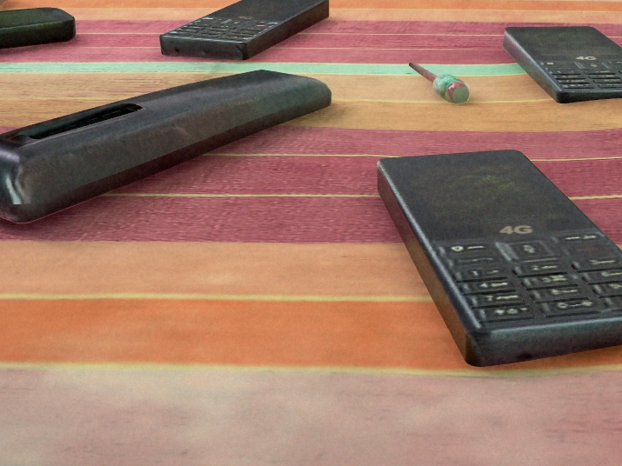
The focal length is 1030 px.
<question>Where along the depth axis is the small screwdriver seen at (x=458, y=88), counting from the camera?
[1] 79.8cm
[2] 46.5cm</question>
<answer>2</answer>
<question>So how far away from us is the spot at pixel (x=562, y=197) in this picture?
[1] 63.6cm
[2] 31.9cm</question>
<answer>2</answer>
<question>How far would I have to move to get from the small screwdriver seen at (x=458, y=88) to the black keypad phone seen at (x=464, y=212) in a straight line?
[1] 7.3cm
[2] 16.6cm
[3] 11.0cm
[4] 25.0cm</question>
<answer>2</answer>
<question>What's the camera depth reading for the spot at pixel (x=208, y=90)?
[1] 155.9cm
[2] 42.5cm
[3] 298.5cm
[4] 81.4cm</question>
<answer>2</answer>
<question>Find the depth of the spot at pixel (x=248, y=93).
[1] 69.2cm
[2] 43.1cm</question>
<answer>2</answer>
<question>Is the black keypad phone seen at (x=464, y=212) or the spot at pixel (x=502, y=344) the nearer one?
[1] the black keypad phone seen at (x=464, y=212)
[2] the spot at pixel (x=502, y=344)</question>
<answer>2</answer>
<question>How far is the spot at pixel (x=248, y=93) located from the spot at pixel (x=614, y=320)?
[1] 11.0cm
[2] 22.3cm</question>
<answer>2</answer>
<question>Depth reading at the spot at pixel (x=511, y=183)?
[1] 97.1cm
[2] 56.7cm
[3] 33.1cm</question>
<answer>3</answer>
